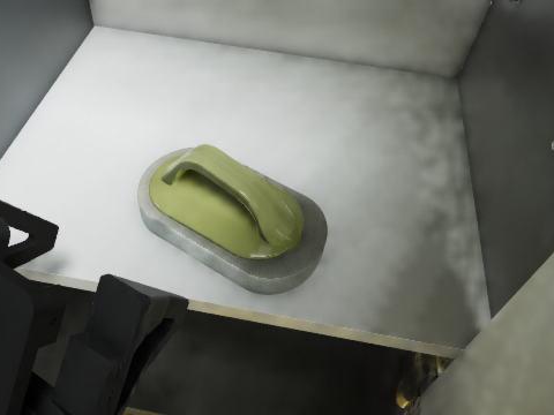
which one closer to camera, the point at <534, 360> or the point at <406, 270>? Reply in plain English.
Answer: Of the point at <534, 360> and the point at <406, 270>, nearest the camera position is the point at <534, 360>.
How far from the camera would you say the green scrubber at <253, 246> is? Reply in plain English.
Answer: The green scrubber at <253, 246> sits 318 mm from the camera.
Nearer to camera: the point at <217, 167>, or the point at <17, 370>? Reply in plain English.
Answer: Looking at the point at <217, 167> and the point at <17, 370>, what sits nearer the lens is the point at <17, 370>.
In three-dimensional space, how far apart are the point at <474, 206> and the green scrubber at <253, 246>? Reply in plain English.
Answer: Measured in 3D, the distance from the point at <474, 206> to the green scrubber at <253, 246> is 185 mm.
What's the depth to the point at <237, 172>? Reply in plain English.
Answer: The distance from the camera to the point at <237, 172> comes out to 317 mm.
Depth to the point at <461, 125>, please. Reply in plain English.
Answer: The depth of the point at <461, 125> is 456 mm.
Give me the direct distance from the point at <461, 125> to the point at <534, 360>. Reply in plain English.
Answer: The real-world distance between the point at <461, 125> and the point at <534, 360> is approximately 306 mm.
